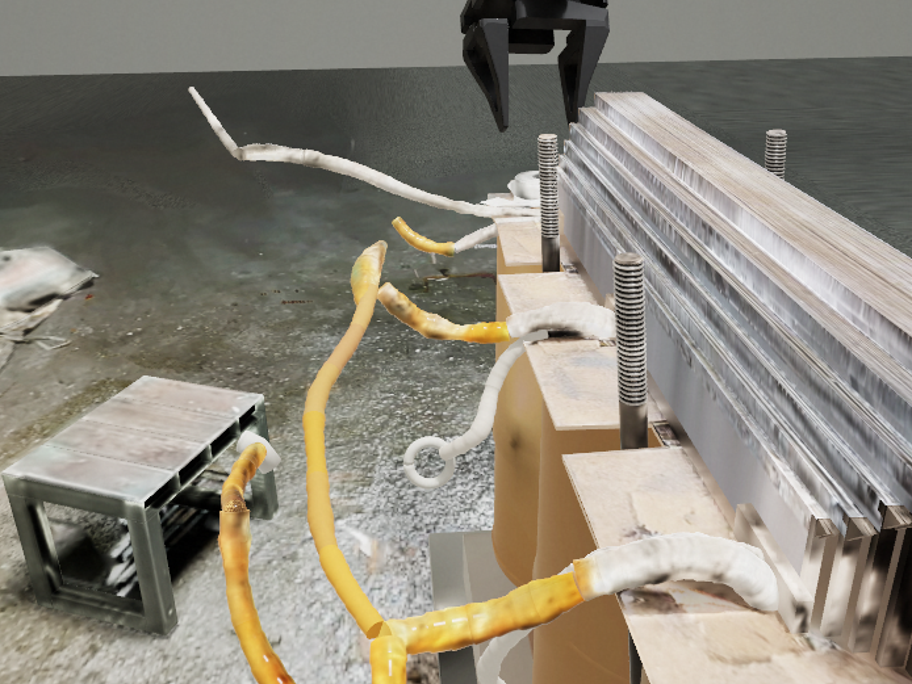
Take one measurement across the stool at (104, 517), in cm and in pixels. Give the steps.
Actual size ≈ 28.7 cm
Opposite edges: (57, 610), (174, 381)
Size in the image = √((174 − 57)² + (610 − 381)²) = 257 px
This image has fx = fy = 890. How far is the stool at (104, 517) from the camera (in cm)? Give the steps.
Depth = focal length × actual size / size in the image = 890 × 28.7 / 257 = 99.4 cm
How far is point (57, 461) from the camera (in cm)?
95.0
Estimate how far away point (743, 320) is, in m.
0.34
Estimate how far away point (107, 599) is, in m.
0.98
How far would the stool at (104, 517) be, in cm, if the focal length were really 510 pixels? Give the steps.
Depth = focal length × actual size / size in the image = 510 × 28.7 / 257 = 57.0 cm
